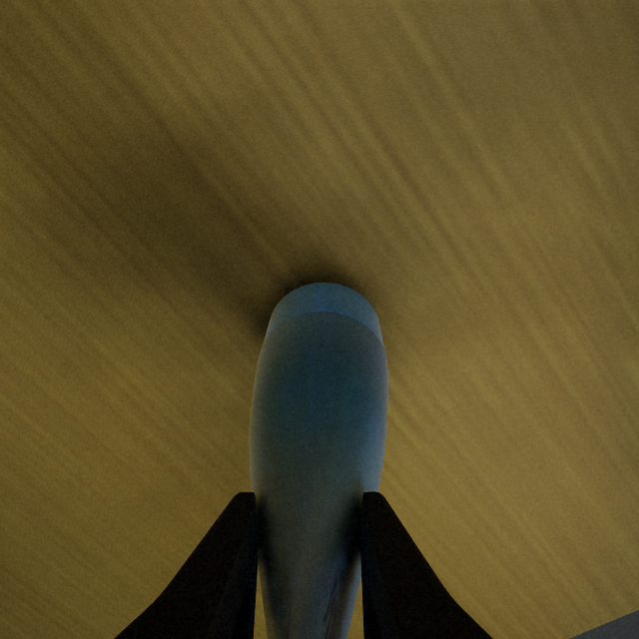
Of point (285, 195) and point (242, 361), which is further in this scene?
point (242, 361)

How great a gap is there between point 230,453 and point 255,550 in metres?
0.11

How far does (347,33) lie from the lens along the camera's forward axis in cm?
15.9

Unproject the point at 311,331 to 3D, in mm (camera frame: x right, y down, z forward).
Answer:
(-2, 3, 153)

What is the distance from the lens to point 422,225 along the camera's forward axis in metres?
0.18

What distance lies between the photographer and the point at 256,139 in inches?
6.73

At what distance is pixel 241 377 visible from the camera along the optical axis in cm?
20.6

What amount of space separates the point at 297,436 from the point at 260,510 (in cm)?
1.4

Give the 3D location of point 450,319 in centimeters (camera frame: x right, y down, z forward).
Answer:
(3.9, 0.0, 19.6)

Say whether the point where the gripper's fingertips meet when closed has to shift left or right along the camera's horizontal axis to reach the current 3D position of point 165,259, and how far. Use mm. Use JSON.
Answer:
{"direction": "left", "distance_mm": 42}

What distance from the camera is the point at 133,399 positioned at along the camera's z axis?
8.24 inches

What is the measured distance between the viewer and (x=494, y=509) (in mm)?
232

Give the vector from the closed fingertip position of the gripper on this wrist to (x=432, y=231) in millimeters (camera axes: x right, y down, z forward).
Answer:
(33, -59, 68)

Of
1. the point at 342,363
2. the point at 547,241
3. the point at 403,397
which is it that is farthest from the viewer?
the point at 403,397

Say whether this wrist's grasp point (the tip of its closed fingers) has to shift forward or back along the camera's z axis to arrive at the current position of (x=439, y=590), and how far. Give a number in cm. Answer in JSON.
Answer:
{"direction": "back", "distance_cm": 3.5}

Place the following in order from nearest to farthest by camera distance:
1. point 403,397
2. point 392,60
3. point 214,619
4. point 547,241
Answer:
point 214,619 < point 392,60 < point 547,241 < point 403,397

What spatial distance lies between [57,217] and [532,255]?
0.435 feet

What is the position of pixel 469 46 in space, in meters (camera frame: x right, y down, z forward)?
(0.037, -0.067, 0.161)

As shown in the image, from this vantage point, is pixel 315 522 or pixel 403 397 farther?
pixel 403 397

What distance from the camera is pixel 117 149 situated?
17.2cm

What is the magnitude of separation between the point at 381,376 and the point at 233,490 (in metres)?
0.10

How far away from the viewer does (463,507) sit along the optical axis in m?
0.23

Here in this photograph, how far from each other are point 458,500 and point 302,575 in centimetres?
15.9

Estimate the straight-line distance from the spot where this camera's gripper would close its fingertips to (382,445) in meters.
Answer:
0.03

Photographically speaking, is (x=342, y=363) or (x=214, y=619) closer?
(x=214, y=619)

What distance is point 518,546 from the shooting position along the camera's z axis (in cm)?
24.1

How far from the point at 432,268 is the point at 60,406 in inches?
4.91
